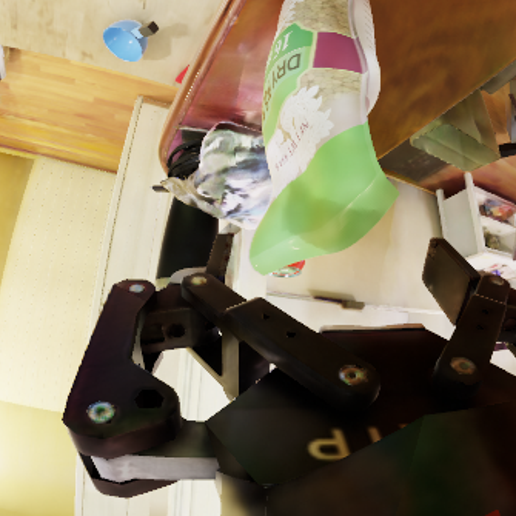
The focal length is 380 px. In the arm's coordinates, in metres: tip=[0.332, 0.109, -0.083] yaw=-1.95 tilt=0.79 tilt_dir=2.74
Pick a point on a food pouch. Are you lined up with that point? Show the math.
Food pouch: at (324, 137)
Where the gripper would land, going straight down: (329, 225)
Offset right in the image ≈ -0.004 m
Offset up in the image ≈ 0.021 m
Image right, in the arm's axes = (cos(yaw), sin(yaw)) = (cos(-1.95), sin(-1.95)) = (-0.370, -0.929)
Image up, in the arm's axes = (-sin(yaw), cos(yaw)) = (0.929, -0.370)
Move = offset right × image right + offset up × image up = -0.004 × (-0.370, -0.929) + 0.021 × (0.929, -0.370) = (0.021, -0.004) m
Target = tip + move = (0.332, 0.109) + (0.021, -0.004) = (0.353, 0.105) m
Distance to move = √(0.021² + (-0.004)²) = 0.021 m
Lined up (within 0.02 m)? 0.021 ≥ 0.02, so no
